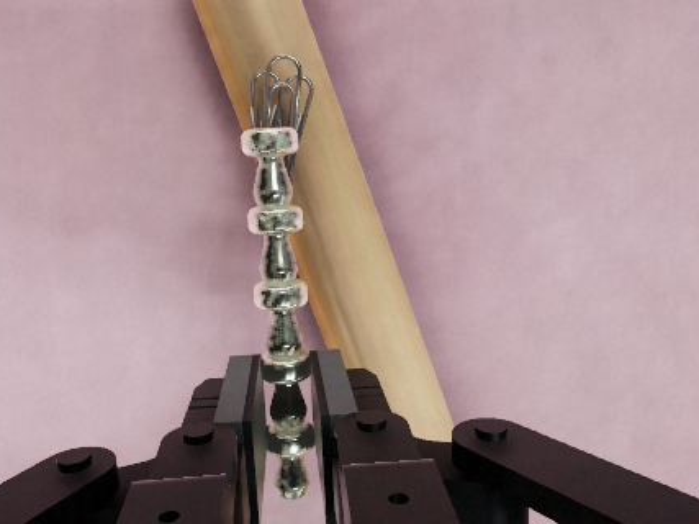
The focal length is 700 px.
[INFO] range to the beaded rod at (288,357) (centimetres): 15.0
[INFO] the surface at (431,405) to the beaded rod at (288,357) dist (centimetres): 5.5
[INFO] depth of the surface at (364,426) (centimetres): 11.2
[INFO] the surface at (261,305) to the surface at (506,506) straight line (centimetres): 6.5
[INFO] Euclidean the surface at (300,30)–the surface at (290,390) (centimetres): 8.5
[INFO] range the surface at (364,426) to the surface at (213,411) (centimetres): 3.6
